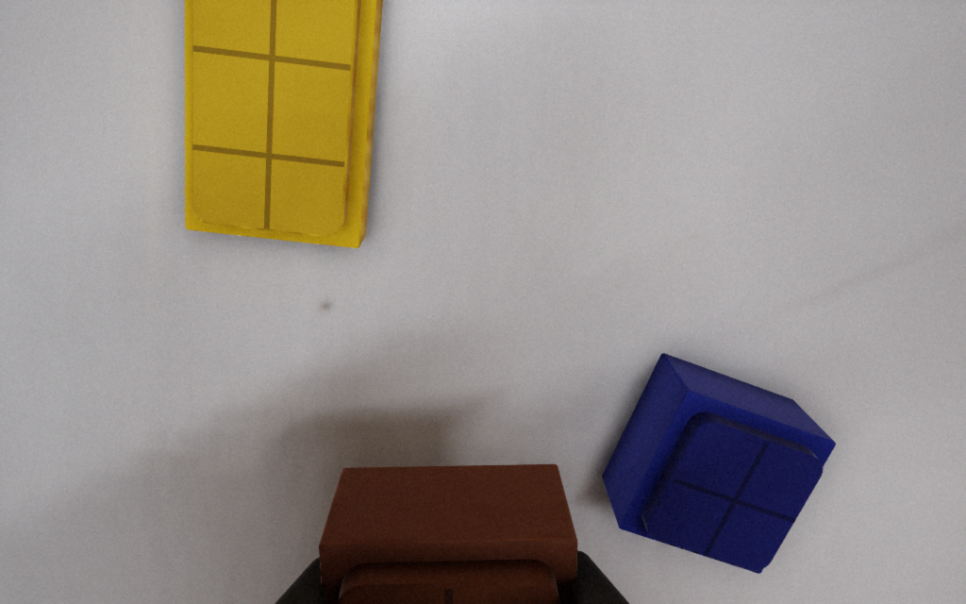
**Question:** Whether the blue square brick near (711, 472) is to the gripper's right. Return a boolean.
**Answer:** True

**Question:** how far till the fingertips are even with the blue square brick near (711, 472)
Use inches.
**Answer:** 1.2 inches forward.

